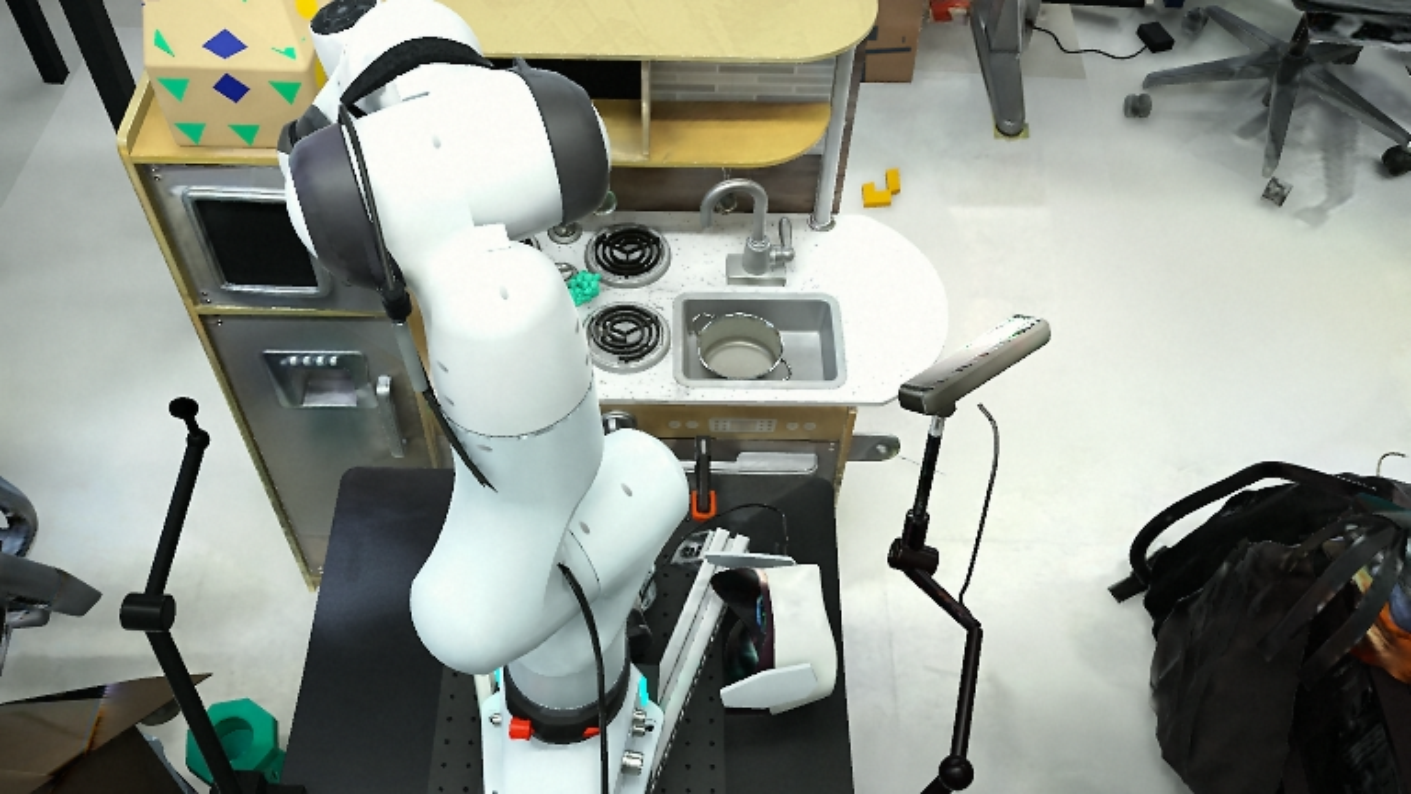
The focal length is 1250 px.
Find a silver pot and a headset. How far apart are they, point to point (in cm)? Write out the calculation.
Silver pot: at (745, 333), depth ≈ 192.8 cm
Headset: at (798, 666), depth ≈ 121.3 cm
Difference across the image ≈ 35.9 cm
Depth difference = 192.8 - 121.3 = 71.5 cm
Total distance = √(difference across the image² + depth difference²) = √(35.9² + 71.5²) = 80.0 cm
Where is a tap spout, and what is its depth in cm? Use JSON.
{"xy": [733, 186], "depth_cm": 178.8}
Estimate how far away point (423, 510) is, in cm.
149.7
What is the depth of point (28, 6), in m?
2.861
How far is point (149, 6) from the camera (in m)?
1.332
